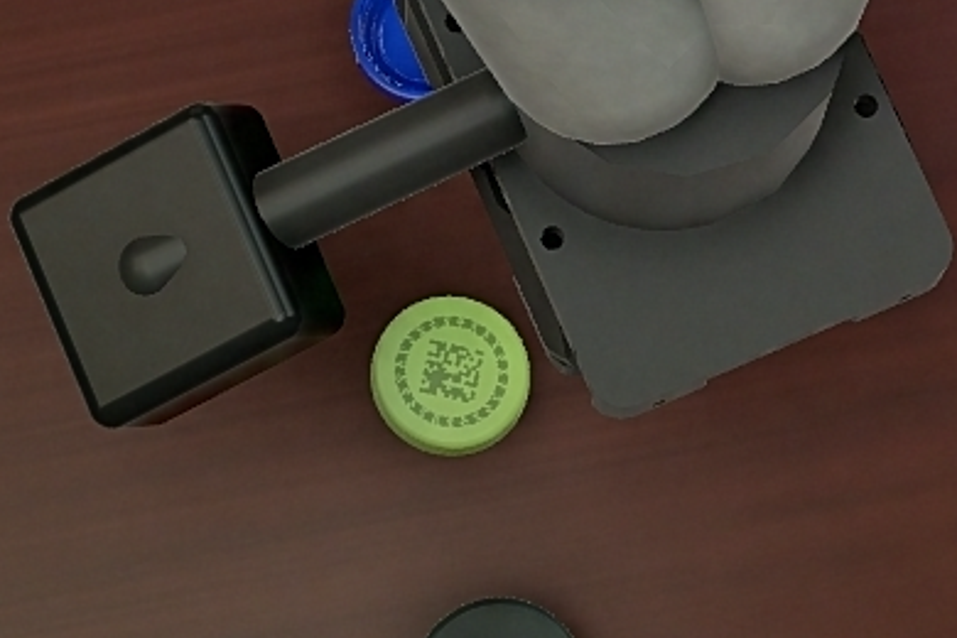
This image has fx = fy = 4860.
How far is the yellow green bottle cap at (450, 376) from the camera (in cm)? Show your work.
Actual size ≈ 3.1 cm
Edge pixels: (370, 376), (530, 376)
Size in pixels = 530 - 370 = 160 px
Depth = focal length · actual size / size in pixels = 4860 · 3.1 / 160 = 94.2 cm
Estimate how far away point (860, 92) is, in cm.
81.0
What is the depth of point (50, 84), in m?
0.959
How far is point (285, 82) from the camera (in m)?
0.961
